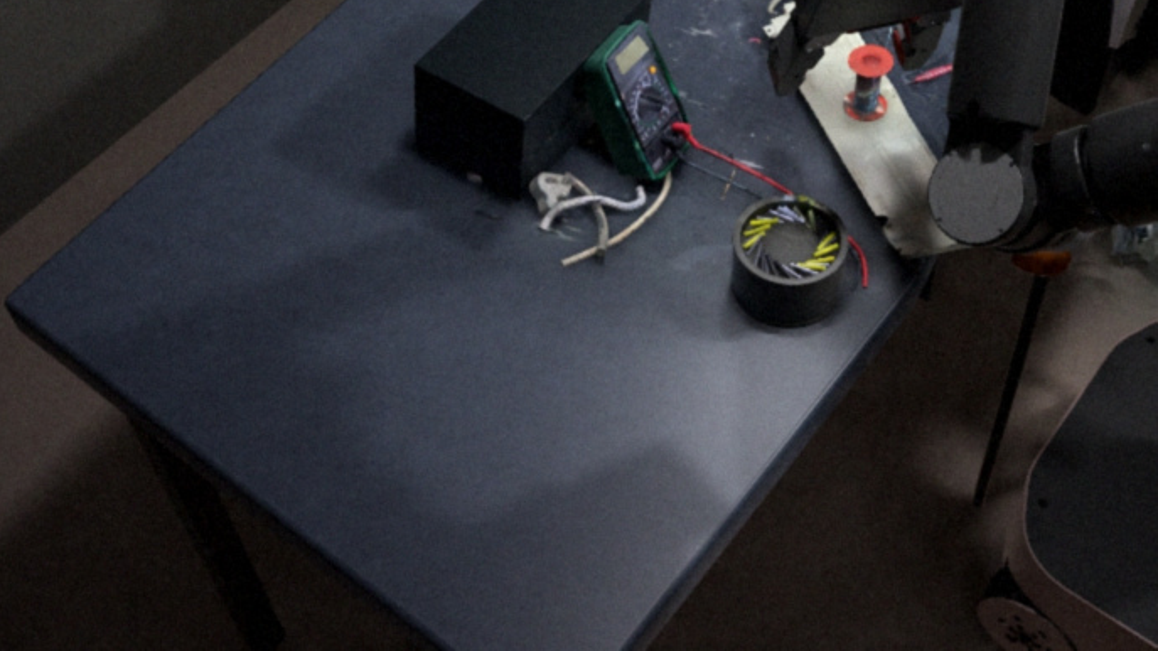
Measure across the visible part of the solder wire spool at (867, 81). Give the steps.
Actual size ≈ 8.0 cm
Edge pixels: (863, 121), (872, 45)
Size in pixels = √((872 - 863)² + (121 - 45)²) = 77 px
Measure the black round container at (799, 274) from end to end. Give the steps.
Actual size ≈ 12.4 cm
Edge pixels: (787, 328), (792, 195)
Size in pixels = √((792 - 787)² + (328 - 195)²) = 133 px
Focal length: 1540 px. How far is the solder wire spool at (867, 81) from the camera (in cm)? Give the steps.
Distance = focal length · actual size / size in pixels = 1540 · 8.0 / 77 = 160.0 cm
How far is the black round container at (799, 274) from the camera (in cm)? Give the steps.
Distance = focal length · actual size / size in pixels = 1540 · 12.4 / 133 = 143.6 cm
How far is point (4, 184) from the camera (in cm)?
269.7
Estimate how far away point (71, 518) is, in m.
2.36
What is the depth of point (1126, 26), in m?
2.00
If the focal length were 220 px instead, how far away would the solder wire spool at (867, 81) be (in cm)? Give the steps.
Distance = focal length · actual size / size in pixels = 220 · 8.0 / 77 = 22.9 cm
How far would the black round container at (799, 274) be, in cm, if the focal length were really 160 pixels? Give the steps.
Distance = focal length · actual size / size in pixels = 160 · 12.4 / 133 = 14.9 cm
